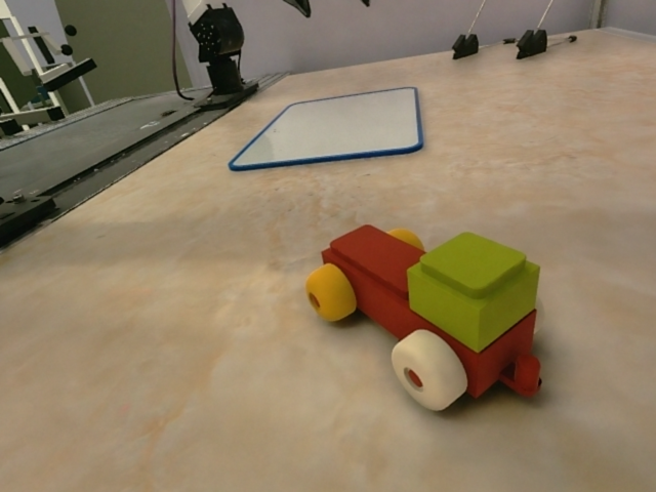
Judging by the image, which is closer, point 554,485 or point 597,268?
point 554,485

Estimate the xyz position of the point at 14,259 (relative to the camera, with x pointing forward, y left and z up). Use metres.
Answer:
(0.326, 0.260, -0.012)

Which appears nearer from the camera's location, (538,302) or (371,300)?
(538,302)

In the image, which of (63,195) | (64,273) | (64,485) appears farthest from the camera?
(63,195)

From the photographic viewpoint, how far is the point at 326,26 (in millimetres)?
1011

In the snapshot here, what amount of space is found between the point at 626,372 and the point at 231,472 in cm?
15.0

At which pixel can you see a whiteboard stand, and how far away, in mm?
[462,48], 794 mm

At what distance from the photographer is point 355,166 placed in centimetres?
37.8

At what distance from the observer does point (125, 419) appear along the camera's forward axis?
0.547ft

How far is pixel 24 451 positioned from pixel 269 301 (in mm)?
121

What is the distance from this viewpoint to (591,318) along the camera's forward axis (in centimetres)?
17.1

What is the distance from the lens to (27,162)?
2.181ft

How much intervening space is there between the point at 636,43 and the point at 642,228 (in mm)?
628

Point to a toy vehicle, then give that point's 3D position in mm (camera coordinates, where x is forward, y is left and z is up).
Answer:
[432,362], at (134, -36, -40)

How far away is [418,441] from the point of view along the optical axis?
5.42 inches

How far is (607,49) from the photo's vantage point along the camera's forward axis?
64.2 cm

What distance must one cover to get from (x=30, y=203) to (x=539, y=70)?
69.3cm

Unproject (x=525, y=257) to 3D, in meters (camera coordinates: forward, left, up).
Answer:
(0.131, -0.066, -0.004)

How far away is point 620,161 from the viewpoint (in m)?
0.29
